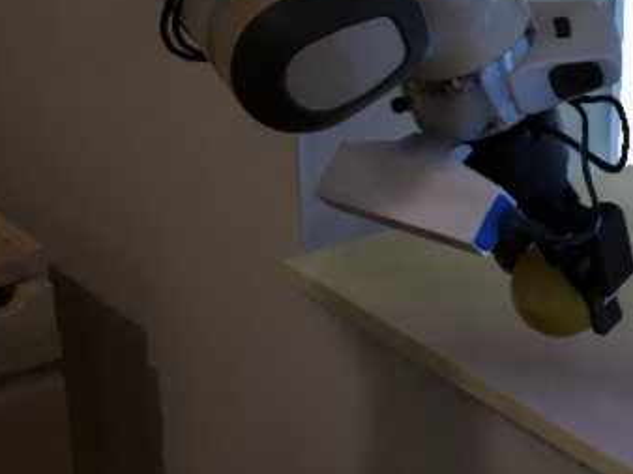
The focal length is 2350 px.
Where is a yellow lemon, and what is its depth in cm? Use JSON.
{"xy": [529, 287], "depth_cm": 146.6}
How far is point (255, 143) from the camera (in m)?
1.76
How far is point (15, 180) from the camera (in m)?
2.18
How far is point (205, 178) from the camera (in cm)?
184.9
